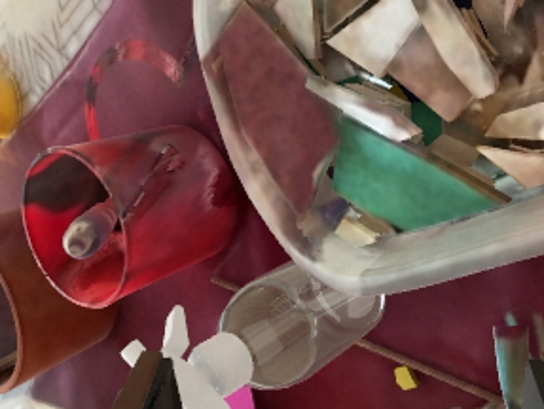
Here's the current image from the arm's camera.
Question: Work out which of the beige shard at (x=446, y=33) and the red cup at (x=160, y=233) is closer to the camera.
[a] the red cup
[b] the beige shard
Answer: b

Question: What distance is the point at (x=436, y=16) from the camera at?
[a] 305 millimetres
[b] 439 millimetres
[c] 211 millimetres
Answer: a

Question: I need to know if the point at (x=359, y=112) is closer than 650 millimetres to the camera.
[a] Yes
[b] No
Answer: a

